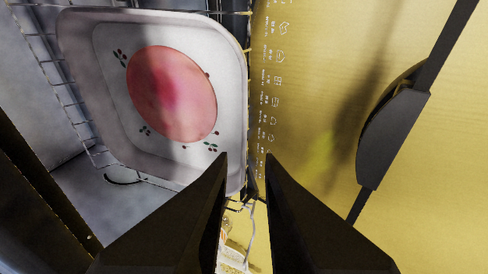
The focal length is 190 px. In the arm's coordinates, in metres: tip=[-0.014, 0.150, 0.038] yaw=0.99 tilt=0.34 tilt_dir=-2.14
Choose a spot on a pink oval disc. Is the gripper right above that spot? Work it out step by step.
Pink oval disc: pixel (167, 75)
Where the gripper would land: (272, 111)
Gap right in the picture ≈ -0.074 m
Gap up in the picture ≈ 0.034 m
Picture right, in the arm's axes = (cos(yaw), sin(yaw)) = (cos(0.99), sin(0.99)) = (0.549, 0.836)
Picture up, in the arm's axes = (-sin(yaw), cos(yaw)) = (-0.836, 0.549)
Move = gap right × picture right + gap up × picture up = -0.074 × (0.549, 0.836) + 0.034 × (-0.836, 0.549) = (-0.069, -0.043) m
Target = tip + move = (-0.014, 0.150) + (-0.069, -0.043) = (-0.083, 0.107) m
Length of the move = √((-0.069)² + (-0.043)²) = 0.081 m
Lined up (within 0.02 m)? 0.081 ≥ 0.02, so no
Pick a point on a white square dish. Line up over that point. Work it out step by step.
White square dish: pixel (105, 55)
Where the gripper would land: (272, 111)
Gap right in the picture ≈ -0.135 m
Gap up in the picture ≈ 0.042 m
Picture right, in the arm's axes = (cos(yaw), sin(yaw)) = (cos(0.99), sin(0.99)) = (0.549, 0.836)
Picture up, in the arm's axes = (-sin(yaw), cos(yaw)) = (-0.836, 0.549)
Move = gap right × picture right + gap up × picture up = -0.135 × (0.549, 0.836) + 0.042 × (-0.836, 0.549) = (-0.109, -0.090) m
Target = tip + move = (-0.014, 0.150) + (-0.109, -0.090) = (-0.123, 0.060) m
Length of the move = √((-0.109)² + (-0.090)²) = 0.141 m
Already lined up (within 0.02 m)? 0.141 ≥ 0.02, so no
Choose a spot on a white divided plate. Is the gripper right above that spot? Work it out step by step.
White divided plate: pixel (230, 263)
Where the gripper would land: (272, 111)
Gap right in the picture ≈ -0.064 m
Gap up in the picture ≈ -0.421 m
Picture right, in the arm's axes = (cos(yaw), sin(yaw)) = (cos(0.99), sin(0.99)) = (0.549, 0.836)
Picture up, in the arm's axes = (-sin(yaw), cos(yaw)) = (-0.836, 0.549)
Move = gap right × picture right + gap up × picture up = -0.064 × (0.549, 0.836) + (-0.421) × (-0.836, 0.549) = (0.317, -0.285) m
Target = tip + move = (-0.014, 0.150) + (0.317, -0.285) = (0.303, -0.135) m
Length of the move = √(0.317² + (-0.285)²) = 0.426 m
Lined up (within 0.02 m)? 0.426 ≥ 0.02, so no
